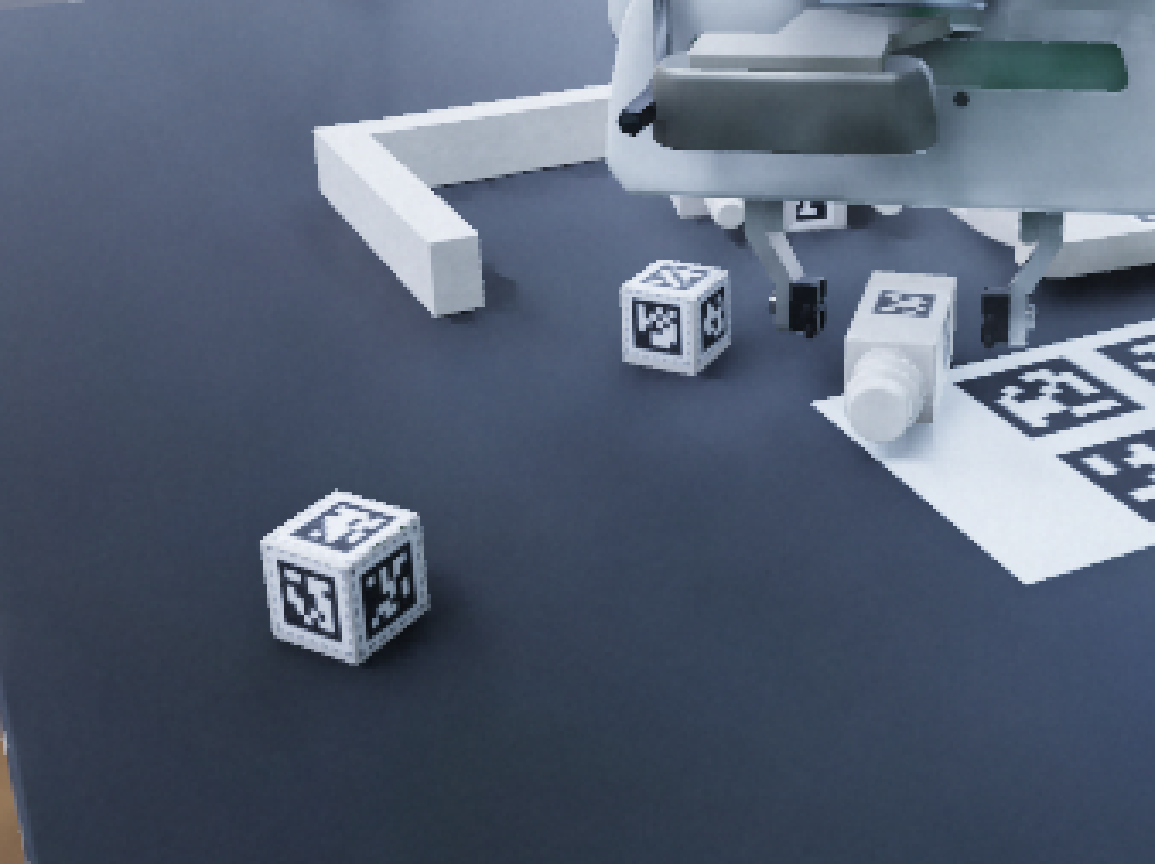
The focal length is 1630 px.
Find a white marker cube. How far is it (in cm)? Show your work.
Pixel: (681, 332)
Edges: (621, 317), (730, 317)
Apparent span = 730 − 621 = 109 px
True span ≈ 4.0 cm
Depth = focal length × true span / apparent span = 1630 × 4.0 / 109 = 59.8 cm
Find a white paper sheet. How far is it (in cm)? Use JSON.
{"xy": [1033, 472], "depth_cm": 51.1}
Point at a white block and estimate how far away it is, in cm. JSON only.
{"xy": [903, 346], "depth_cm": 53.4}
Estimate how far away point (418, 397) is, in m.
0.57
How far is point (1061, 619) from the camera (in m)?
0.44
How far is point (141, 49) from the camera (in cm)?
103.5
